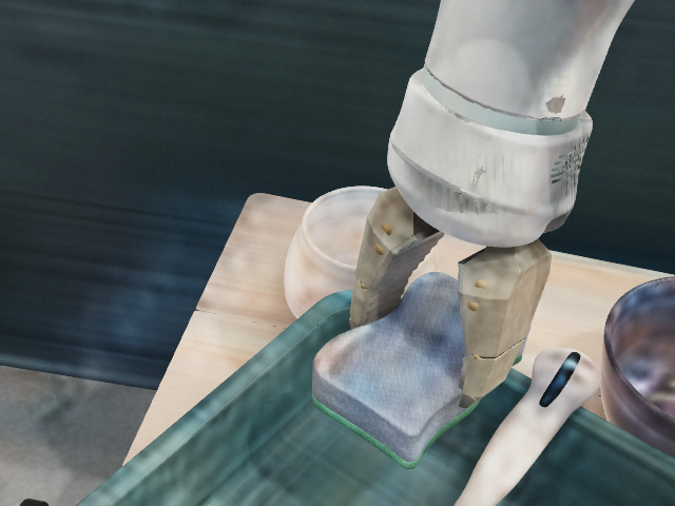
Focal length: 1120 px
Query: Please report how much more distance separates the camera from pixel (653, 396) than from the white brush seen at (548, 390).
[a] 15.8 cm
[b] 10.3 cm
[c] 24.1 cm
[d] 6.8 cm
Result: [b]
Query: Please report how much more distance separates the camera from pixel (353, 474) than from the blue grey sponge seen at (419, 347).
[a] 9.6 cm
[b] 6.1 cm
Result: [a]
Query: Please report how much more distance separates the camera from pixel (655, 391) than from pixel (496, 502).
[a] 7.2 cm
[b] 1.8 cm
[c] 14.5 cm
[d] 3.6 cm
Result: [c]
Query: Tell me which of pixel (548, 102) and pixel (129, 498) is more distant from the lens.
[a] pixel (129, 498)
[b] pixel (548, 102)
Result: [a]
Query: The blue grey sponge seen at (419, 347) to the white brush seen at (548, 390), how far?
[a] 33.6 cm
[b] 60.8 cm
[c] 10.2 cm
[d] 18.5 cm
Result: [c]
Query: Depth reading at pixel (204, 407)?
[a] 65.9 cm
[b] 35.1 cm
Result: [a]
Query: What is the direct line distance between pixel (204, 407) and pixel (496, 502)?
[a] 2.9 cm
[b] 9.7 cm
[c] 5.3 cm
[d] 17.8 cm
Result: [d]
